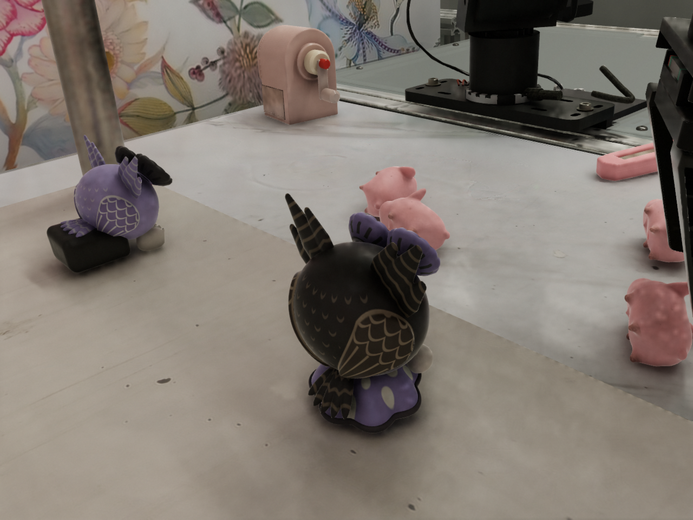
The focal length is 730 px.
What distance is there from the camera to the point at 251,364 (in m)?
0.225

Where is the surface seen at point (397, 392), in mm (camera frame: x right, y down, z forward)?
(13, 35, 192)

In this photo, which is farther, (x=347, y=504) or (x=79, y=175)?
(x=79, y=175)

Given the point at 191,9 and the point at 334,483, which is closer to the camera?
the point at 334,483

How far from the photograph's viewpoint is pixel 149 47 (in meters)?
0.776

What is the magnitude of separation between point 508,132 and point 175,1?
38.2 cm

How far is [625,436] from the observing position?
18.5cm

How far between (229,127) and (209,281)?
0.473 m

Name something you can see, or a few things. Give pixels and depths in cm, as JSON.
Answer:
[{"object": "pink box cutter", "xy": [638, 157], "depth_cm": 52.9}, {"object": "pink pig toy", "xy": [661, 342], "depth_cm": 31.0}]

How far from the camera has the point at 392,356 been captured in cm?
17.5

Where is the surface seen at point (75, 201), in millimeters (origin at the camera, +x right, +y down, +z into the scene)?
(-112, -24, 302)

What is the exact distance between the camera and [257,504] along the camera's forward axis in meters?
0.172

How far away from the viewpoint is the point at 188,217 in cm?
33.8

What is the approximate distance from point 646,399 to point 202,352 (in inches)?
7.26

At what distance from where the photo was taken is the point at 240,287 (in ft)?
0.890

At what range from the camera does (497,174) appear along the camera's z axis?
1.827 feet

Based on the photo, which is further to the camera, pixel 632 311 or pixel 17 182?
pixel 17 182

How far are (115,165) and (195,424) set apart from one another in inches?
5.44
